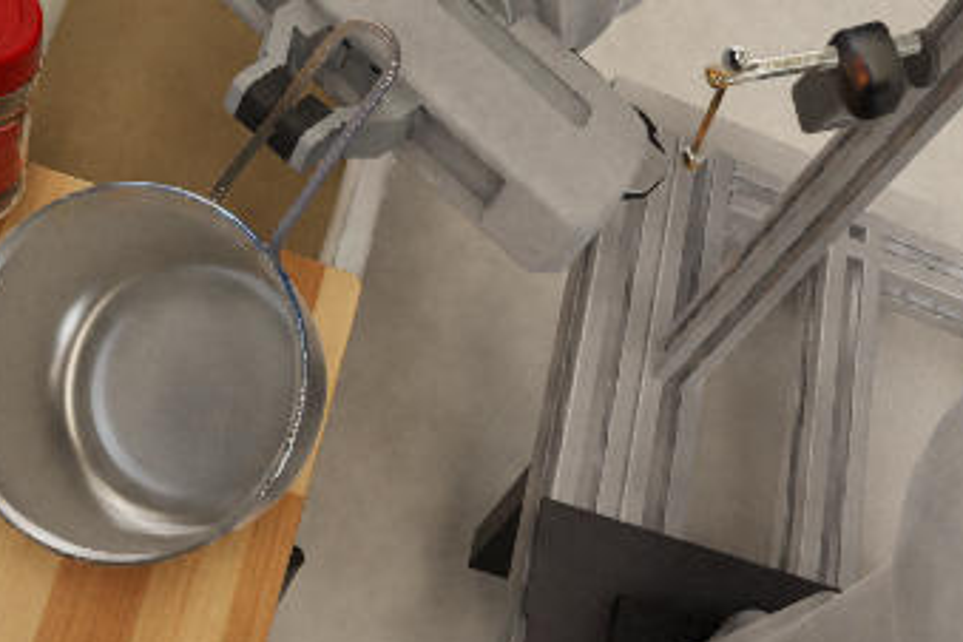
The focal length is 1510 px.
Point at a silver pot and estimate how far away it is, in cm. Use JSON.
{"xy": [149, 365], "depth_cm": 54.7}
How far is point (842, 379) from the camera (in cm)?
70.4
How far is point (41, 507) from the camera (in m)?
0.52
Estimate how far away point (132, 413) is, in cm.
54.8
